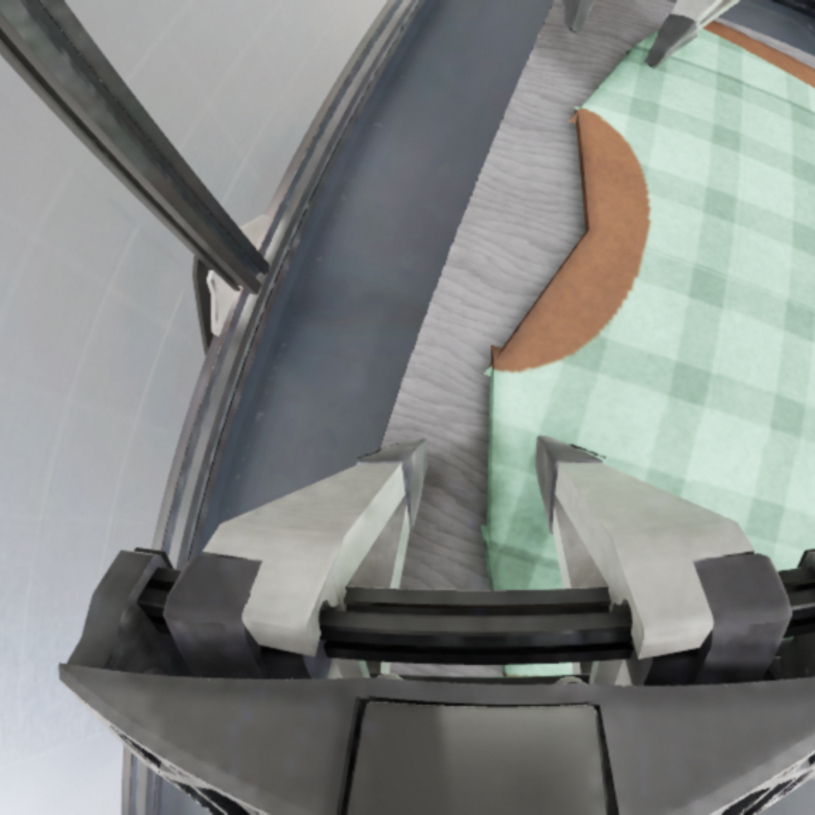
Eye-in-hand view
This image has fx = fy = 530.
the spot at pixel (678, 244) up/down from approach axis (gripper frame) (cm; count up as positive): 5.6
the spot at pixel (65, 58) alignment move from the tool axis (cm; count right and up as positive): [-13.1, 14.0]
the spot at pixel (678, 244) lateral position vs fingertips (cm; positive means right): 7.7
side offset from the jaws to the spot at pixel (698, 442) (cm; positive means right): 7.6
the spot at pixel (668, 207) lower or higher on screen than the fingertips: higher
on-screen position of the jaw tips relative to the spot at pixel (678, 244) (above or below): below
